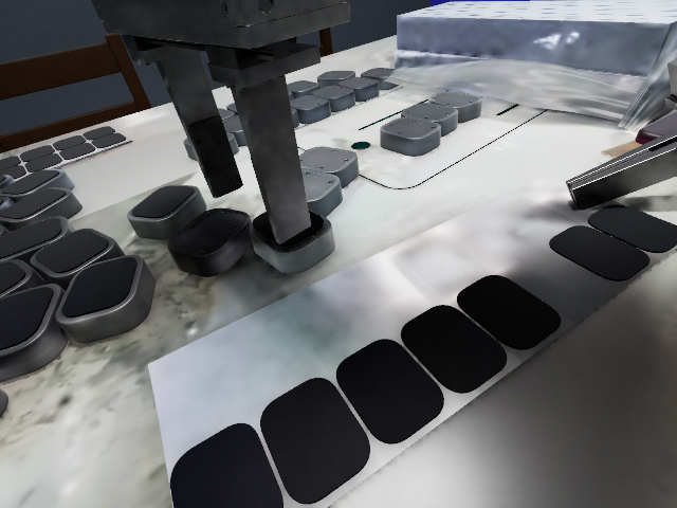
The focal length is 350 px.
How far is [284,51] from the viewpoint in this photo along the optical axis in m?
0.115

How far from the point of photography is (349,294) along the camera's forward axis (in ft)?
0.763

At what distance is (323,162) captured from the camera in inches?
13.75

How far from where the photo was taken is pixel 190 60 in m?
0.205

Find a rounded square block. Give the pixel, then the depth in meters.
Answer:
[102,298], 0.229 meters

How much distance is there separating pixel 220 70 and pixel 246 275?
0.158 m

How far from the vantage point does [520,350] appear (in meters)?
0.189

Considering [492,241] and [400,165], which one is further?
[400,165]

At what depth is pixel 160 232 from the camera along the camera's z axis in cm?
30.6

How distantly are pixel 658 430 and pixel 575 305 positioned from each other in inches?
2.79

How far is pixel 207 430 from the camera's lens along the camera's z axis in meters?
0.176

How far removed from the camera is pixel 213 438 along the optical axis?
6.71 inches

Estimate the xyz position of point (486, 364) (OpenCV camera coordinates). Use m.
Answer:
(0.077, 0.058, 0.184)

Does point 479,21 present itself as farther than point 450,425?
Yes

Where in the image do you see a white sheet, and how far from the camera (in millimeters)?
(285, 356), 203 millimeters

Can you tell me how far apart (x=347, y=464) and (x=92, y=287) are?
0.665 feet

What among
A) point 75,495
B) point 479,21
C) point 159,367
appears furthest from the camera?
point 479,21

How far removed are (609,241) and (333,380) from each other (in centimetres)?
21.1

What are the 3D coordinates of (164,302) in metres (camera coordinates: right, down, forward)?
(-0.124, 0.034, 0.252)
